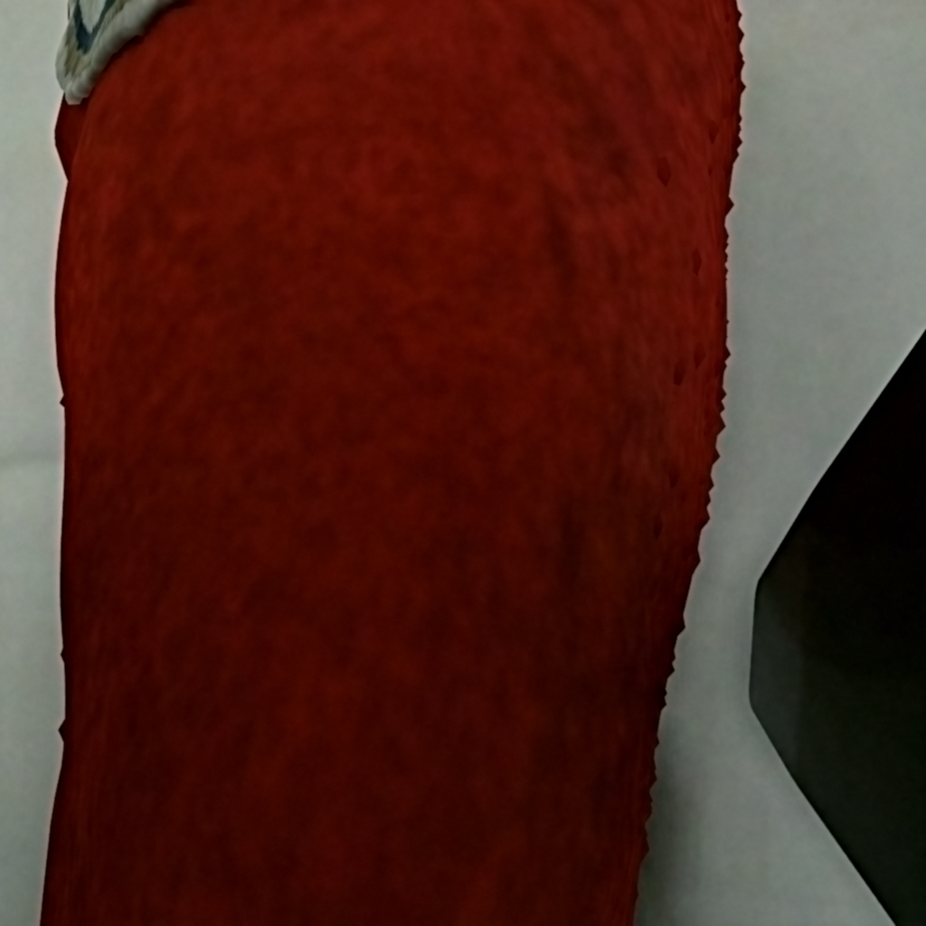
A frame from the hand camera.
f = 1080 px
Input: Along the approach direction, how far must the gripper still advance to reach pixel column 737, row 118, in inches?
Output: 1.1 in.
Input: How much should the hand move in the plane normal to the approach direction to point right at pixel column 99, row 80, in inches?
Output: 0.8 in left and 1.9 in up.
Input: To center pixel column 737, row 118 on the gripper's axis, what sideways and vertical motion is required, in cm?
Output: 4.0 cm right and 4.7 cm up.
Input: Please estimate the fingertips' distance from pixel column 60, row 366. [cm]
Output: 3.5 cm.
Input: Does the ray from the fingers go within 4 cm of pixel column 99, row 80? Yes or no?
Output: No.
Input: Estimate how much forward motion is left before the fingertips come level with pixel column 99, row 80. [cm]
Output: 0.7 cm.
